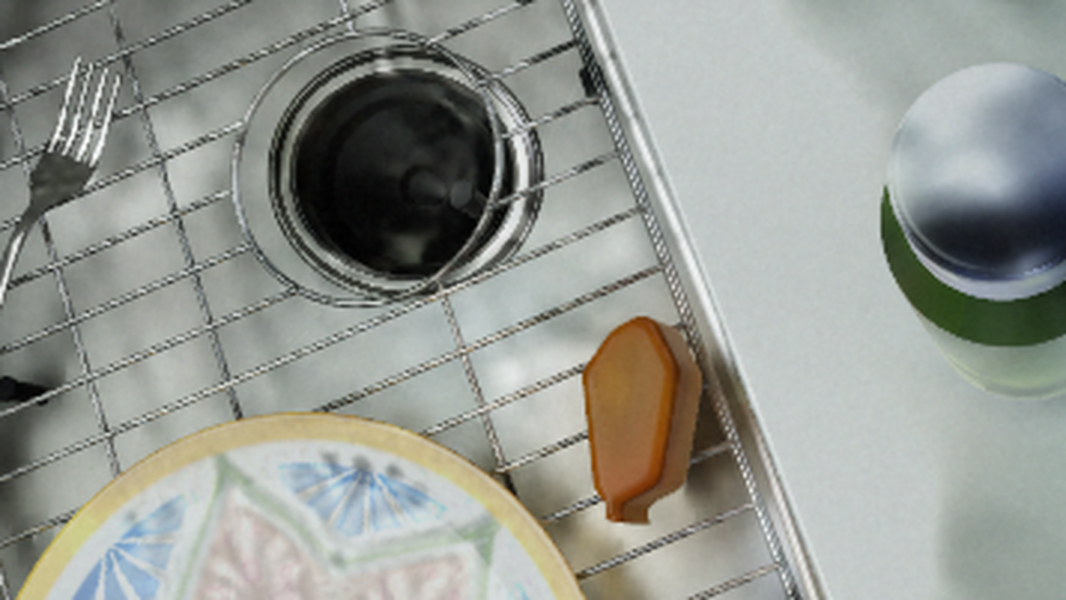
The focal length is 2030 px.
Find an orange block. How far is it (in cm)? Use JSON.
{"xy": [631, 401], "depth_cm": 77.5}
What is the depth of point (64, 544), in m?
0.834
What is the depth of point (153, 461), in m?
0.835
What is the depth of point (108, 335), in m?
0.900
